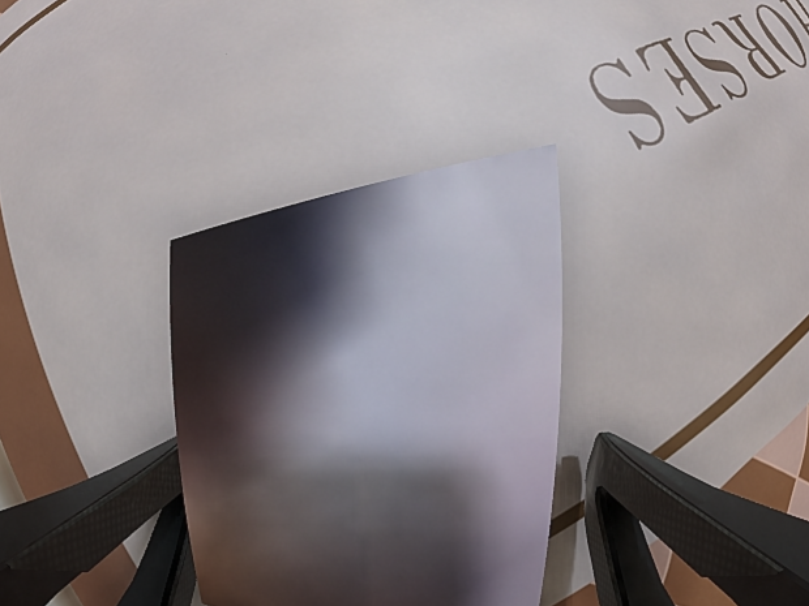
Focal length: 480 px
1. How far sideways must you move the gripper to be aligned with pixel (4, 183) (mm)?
left by 128 mm
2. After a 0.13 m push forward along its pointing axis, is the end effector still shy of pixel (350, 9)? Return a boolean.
false
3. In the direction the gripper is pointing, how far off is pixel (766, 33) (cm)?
8.1 cm
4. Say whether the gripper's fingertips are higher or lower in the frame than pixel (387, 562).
higher
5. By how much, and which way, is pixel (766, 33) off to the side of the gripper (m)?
right by 0.143 m
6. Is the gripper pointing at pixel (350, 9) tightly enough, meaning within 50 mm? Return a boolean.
false
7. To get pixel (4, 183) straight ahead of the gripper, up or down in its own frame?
up
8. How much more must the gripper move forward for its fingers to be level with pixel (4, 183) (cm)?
4.6 cm
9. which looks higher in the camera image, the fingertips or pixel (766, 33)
pixel (766, 33)
